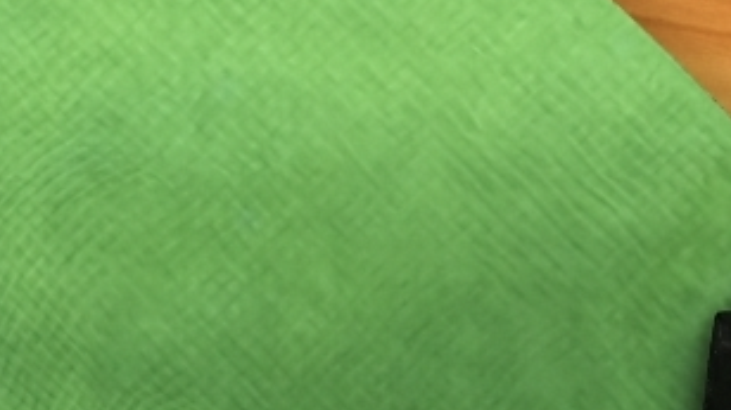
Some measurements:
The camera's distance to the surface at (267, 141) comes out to 0.192 metres.
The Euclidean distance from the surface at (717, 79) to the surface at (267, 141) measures 0.058 metres.
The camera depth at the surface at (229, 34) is 0.188 metres.
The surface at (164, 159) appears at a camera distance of 0.195 metres.
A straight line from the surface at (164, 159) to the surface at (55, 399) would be 0.036 metres long.
